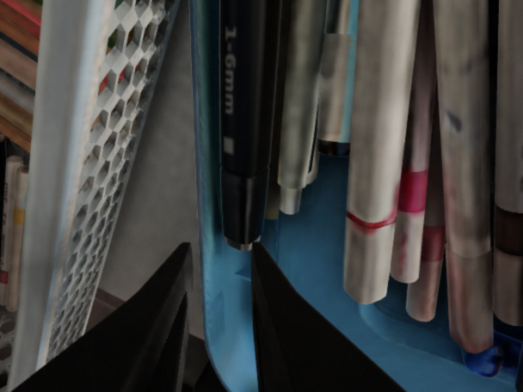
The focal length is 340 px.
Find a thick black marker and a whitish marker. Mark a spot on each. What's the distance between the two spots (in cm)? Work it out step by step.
Thick black marker: pixel (245, 192), depth ~ 12.3 cm
Whitish marker: pixel (465, 80), depth ~ 8.1 cm
Difference across the image ~ 6.0 cm
Depth difference = 12.3 - 8.1 = 4.2 cm
Distance = sqrt(difference across the image**2 + depth difference**2) = sqrt(6.0**2 + 4.2**2) = 7.3 cm
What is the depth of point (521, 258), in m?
0.090
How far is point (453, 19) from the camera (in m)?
0.078
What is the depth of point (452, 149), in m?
0.091
